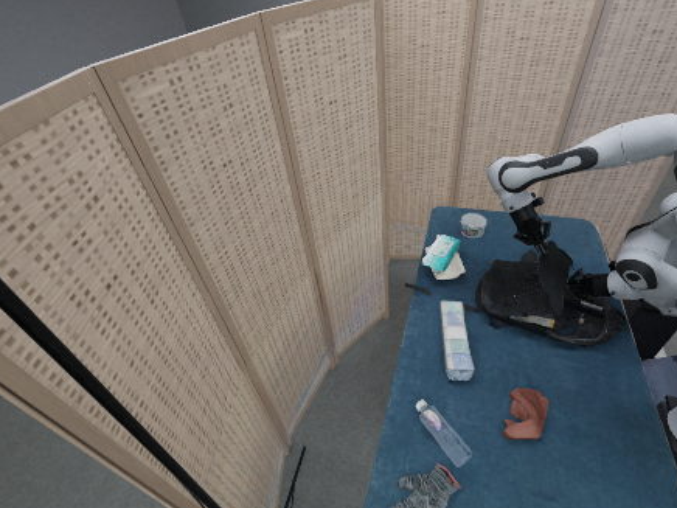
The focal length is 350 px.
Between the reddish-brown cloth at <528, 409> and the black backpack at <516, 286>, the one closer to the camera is the reddish-brown cloth.
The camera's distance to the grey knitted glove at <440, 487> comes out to 92 cm.
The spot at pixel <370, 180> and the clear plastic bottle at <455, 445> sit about 103 cm from each other.
